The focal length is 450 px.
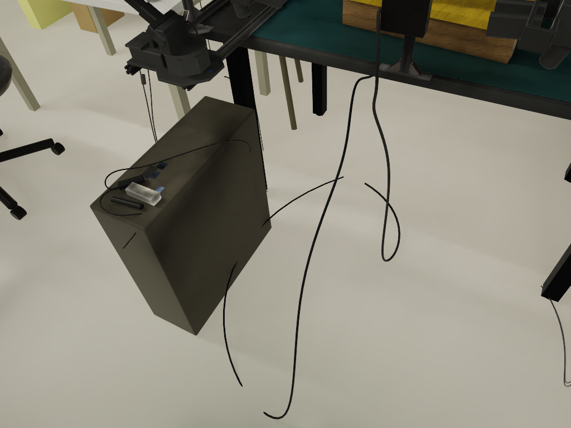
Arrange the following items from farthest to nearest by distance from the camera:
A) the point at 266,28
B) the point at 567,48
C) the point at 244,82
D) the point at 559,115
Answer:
the point at 244,82 > the point at 266,28 > the point at 559,115 > the point at 567,48

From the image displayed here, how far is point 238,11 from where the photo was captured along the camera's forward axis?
0.84 meters

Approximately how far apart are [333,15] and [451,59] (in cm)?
35.9

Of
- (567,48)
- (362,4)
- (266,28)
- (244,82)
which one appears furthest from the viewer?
(244,82)

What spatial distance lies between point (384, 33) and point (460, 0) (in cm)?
18.7

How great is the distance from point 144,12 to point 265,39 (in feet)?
1.05

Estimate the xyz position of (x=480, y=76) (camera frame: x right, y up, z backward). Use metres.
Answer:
(0.428, 0.301, -0.985)

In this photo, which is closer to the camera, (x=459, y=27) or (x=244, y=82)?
(x=459, y=27)

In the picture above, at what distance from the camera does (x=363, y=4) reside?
1111 millimetres

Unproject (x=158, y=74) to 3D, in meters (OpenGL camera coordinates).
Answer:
(-0.291, 0.319, -1.031)

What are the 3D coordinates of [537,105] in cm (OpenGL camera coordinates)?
(51.9, 22.5, -92.6)

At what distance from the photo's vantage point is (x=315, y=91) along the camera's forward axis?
2.02 metres

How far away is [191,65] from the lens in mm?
1003

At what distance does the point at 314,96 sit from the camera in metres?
2.05

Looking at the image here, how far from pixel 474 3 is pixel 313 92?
1.07 meters

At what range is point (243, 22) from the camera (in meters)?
1.23

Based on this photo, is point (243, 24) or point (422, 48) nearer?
point (422, 48)

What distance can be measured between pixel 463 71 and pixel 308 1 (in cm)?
52.0

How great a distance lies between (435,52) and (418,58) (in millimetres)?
51

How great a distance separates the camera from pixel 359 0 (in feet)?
3.57

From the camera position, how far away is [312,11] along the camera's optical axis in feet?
4.07

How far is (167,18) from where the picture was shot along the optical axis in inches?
38.15

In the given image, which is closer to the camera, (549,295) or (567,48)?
(567,48)
